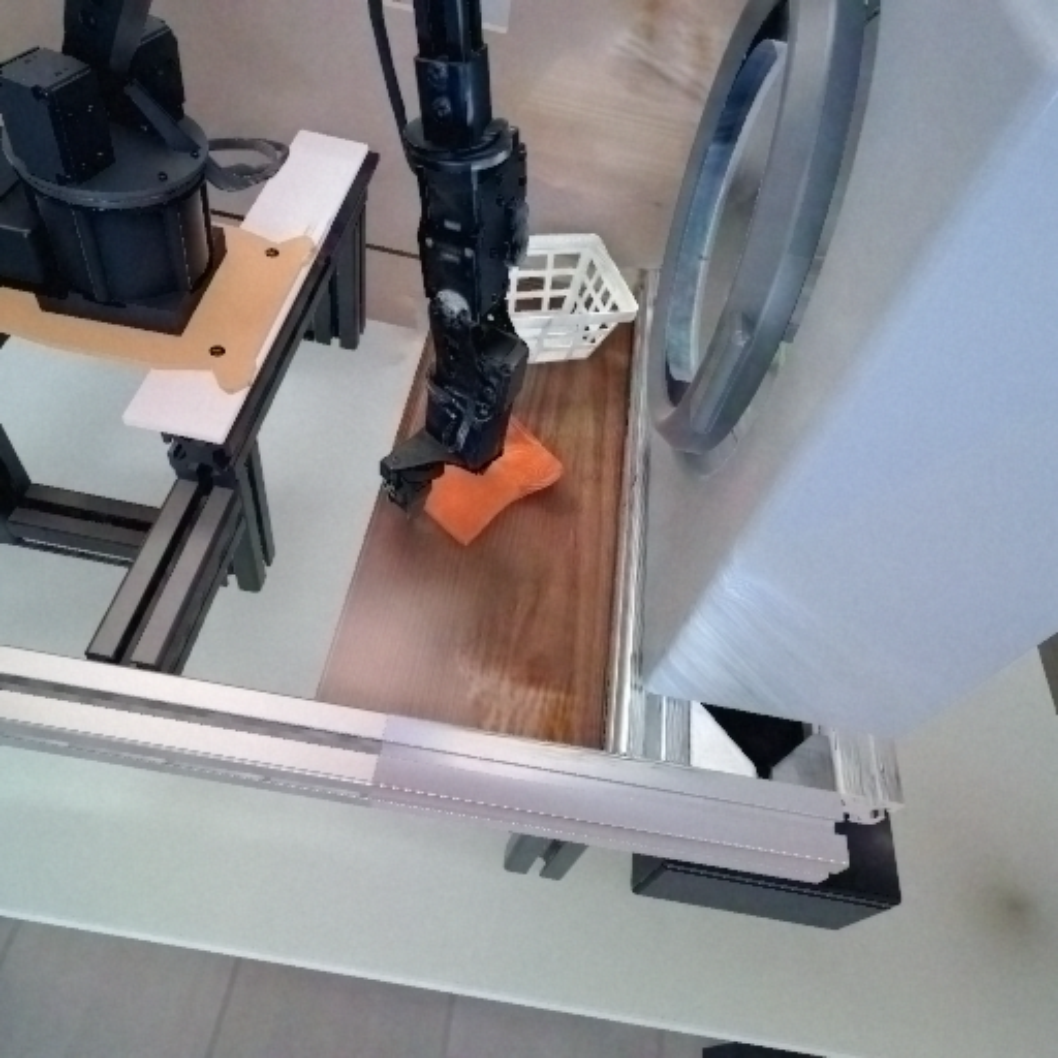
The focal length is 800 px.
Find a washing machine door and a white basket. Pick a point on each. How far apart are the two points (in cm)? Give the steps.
Washing machine door: pixel (740, 327), depth ≈ 32.7 cm
White basket: pixel (561, 341), depth ≈ 67.6 cm
Offset across the image ≈ 9.6 cm
Depth offset = 67.6 − 32.7 = 34.9 cm
Straight-line distance = √(offset across the image² + depth offset²) = √(9.6² + 34.9²) = 36.2 cm
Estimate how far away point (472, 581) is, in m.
0.523
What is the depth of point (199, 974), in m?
1.102
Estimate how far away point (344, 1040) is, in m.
1.085
